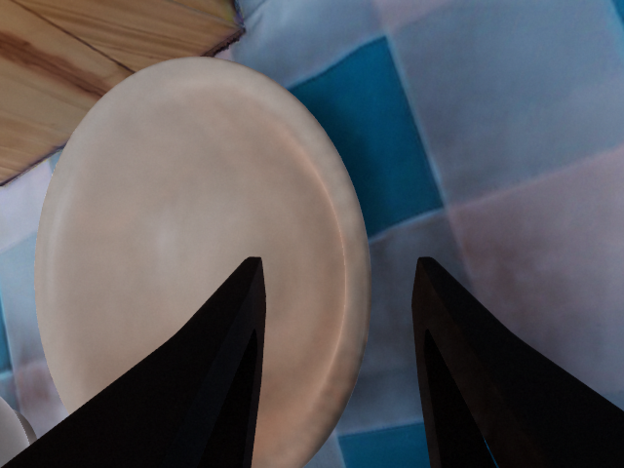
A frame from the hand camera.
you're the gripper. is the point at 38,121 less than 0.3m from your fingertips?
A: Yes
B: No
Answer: A
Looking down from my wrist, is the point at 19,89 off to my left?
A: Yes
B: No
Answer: A
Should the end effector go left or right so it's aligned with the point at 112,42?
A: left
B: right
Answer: A
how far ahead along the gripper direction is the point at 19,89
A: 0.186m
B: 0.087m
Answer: B
